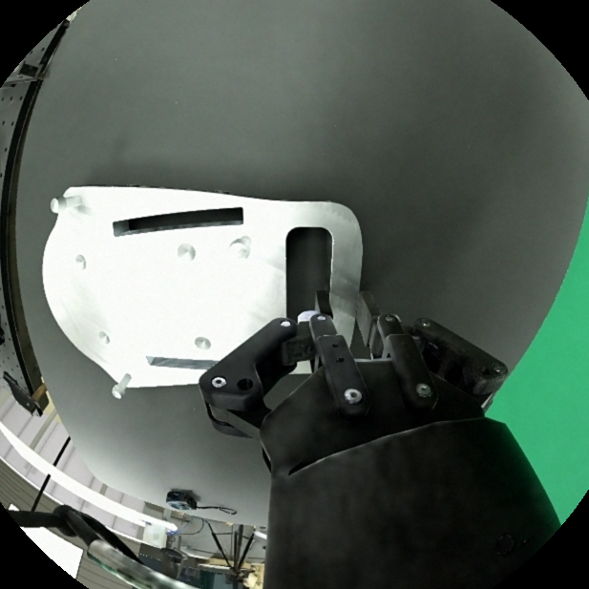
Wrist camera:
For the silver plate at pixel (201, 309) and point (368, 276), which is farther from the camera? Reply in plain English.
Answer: Of the silver plate at pixel (201, 309) and point (368, 276), the more distant from the viewpoint is point (368, 276).
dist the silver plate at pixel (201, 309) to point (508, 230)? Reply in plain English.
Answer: The silver plate at pixel (201, 309) and point (508, 230) are 287 mm apart.
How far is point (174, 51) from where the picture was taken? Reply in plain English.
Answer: In this image, the depth of point (174, 51) is roughly 101 mm.
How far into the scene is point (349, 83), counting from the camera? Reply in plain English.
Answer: From where the picture was taken, point (349, 83) is about 124 mm away.
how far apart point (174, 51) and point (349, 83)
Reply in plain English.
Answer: A straight line from point (174, 51) to point (349, 83) would be 134 mm long.
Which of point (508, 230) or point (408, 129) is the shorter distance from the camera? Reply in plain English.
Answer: Between point (508, 230) and point (408, 129), the one more in the foreground is point (408, 129).
